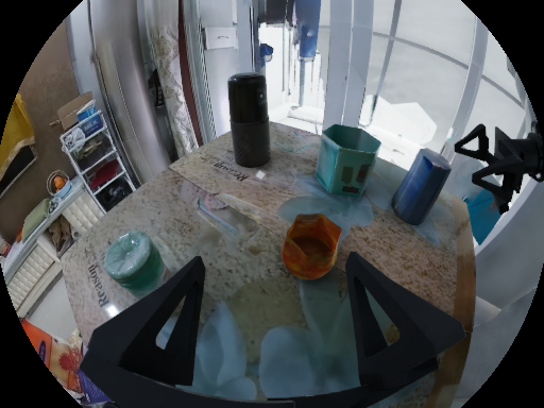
(1) Given the blue cup @ (x=424, y=185) and the green white cup @ (x=140, y=261), return the one farther from the camera.
Solution: Farther: the blue cup
(2) Quick sanity check: the orange cup @ (x=312, y=241) more than 480mm out from the camera? (yes/no)
Solution: No
(3) how about the teal hexagonal tub @ (x=347, y=166), is it farther than 100mm from the camera
(yes/no)
Solution: Yes
(4) How far does the spot at pixel (x=230, y=387) lie from the point of view of this shot?
Solution: That's 129mm.
(5) Measure the straight-line distance from the teal hexagonal tub @ (x=347, y=166) to the orange cup @ (x=312, y=241).
Solution: Around 128mm, point to point.
(6) What's the z-distance of the spot at pixel (x=168, y=180) from the camera?
Solution: Around 360mm.
(7) Depth of the spot at pixel (x=264, y=217) from the viewer?
Solution: Roughly 290mm.
